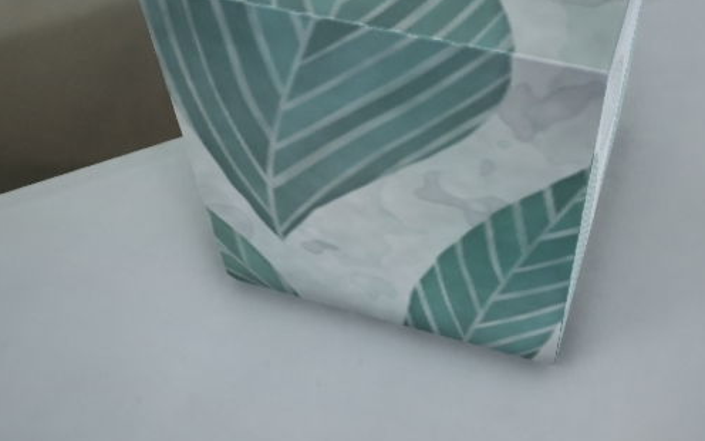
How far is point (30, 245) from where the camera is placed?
1.141 feet

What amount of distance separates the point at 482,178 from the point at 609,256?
0.103 m

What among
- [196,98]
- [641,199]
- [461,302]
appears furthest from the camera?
[641,199]

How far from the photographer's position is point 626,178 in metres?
0.345

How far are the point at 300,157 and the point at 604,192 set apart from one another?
13.2cm

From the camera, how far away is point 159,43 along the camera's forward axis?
0.244 meters

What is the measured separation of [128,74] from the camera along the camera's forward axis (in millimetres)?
605

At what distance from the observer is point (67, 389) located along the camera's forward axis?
12.28 inches

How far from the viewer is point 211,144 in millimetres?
272

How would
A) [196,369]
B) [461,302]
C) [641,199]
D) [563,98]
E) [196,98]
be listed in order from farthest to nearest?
[641,199], [196,369], [461,302], [196,98], [563,98]

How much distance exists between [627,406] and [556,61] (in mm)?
134

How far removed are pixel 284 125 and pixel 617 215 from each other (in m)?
0.140

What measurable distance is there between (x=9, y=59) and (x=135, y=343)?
309mm

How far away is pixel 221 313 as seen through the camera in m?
0.324

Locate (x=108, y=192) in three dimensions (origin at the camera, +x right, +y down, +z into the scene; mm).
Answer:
(-90, -10, 360)

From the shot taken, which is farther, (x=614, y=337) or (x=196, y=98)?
(x=614, y=337)

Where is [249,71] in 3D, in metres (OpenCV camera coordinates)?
(-0.026, -0.037, 0.241)

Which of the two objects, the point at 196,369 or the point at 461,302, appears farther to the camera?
the point at 196,369

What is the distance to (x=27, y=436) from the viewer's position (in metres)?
0.303

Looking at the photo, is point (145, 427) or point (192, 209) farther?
point (192, 209)

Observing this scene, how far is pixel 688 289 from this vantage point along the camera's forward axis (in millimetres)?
315

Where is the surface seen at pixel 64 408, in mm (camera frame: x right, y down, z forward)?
(-91, 59, 308)

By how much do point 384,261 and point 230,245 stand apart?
0.181ft
